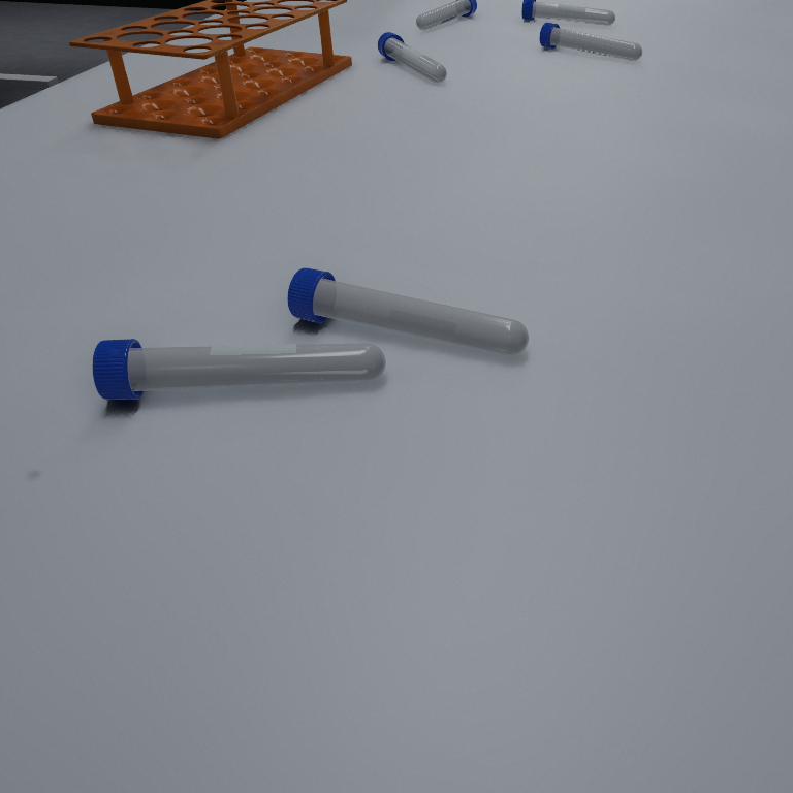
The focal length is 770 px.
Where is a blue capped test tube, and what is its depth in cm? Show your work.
Pixel: (324, 368)
Endpoints: (128, 369), (386, 362)
Size in the image = sqrt((386 - 128)**2 + (369 - 362)**2) = 258 px
Physical size ~ 9.0 cm
Distance from the camera = focal length * physical size / size in the image = 770 * 9.0 / 258 = 26.9 cm
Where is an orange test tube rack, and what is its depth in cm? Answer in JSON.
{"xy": [211, 109], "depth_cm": 54.5}
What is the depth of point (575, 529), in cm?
23.6
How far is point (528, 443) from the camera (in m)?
0.27
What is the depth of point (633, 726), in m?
0.18
